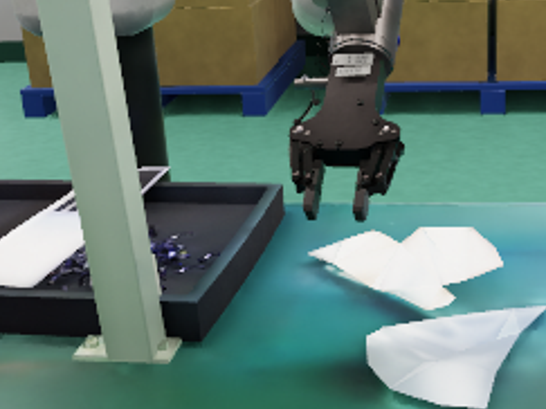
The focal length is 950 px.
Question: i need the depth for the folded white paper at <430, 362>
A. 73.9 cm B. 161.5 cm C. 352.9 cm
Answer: A.

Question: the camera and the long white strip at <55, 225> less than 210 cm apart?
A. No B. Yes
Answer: B.

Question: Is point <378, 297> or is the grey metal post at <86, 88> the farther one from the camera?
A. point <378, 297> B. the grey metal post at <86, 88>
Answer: A.

